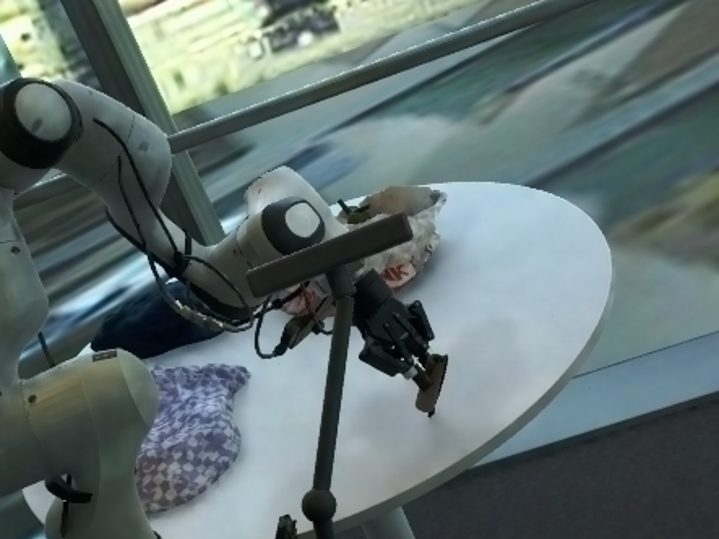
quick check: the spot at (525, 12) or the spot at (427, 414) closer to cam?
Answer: the spot at (427, 414)
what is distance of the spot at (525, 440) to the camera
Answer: 3.16 m
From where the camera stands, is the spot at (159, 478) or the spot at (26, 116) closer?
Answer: the spot at (26, 116)
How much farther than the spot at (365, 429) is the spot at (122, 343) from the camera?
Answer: 0.44 m
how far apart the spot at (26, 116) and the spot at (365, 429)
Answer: 0.74 m
